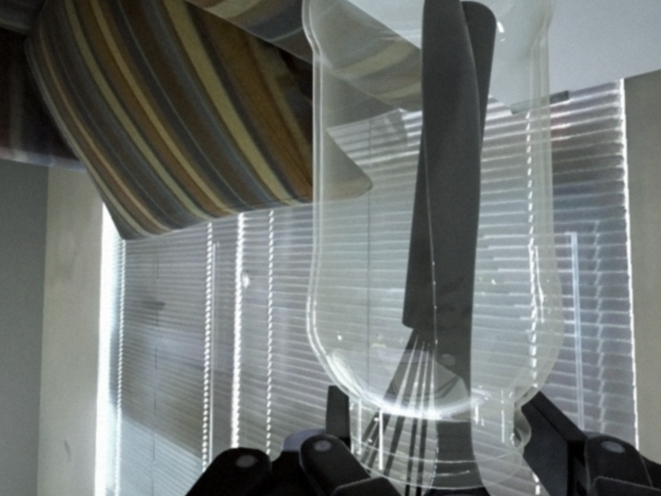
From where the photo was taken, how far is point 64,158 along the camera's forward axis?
828 millimetres

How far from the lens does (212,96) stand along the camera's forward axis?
452 millimetres

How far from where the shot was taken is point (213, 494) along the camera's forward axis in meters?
0.09

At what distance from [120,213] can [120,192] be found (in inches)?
2.44

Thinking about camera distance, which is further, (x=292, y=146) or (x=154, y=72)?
(x=154, y=72)

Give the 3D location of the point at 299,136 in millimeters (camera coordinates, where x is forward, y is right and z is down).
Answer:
(451, -32, -115)

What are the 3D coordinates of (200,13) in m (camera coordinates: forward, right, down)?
(0.413, -0.123, -0.223)

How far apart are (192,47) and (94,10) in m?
0.17

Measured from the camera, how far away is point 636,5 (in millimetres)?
234

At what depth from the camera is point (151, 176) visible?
0.64 meters

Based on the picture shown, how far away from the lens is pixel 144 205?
2.330ft

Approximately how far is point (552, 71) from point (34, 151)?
834mm

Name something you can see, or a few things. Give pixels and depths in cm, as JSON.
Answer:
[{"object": "clear glass jar", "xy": [434, 85], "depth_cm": 11.7}]

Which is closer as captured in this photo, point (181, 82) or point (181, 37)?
point (181, 37)

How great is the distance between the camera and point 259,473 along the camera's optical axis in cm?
10.0

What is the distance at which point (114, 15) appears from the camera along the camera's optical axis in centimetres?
47.9

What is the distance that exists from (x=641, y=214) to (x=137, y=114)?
2.349ft

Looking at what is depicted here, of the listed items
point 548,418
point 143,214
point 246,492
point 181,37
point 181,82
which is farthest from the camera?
point 143,214
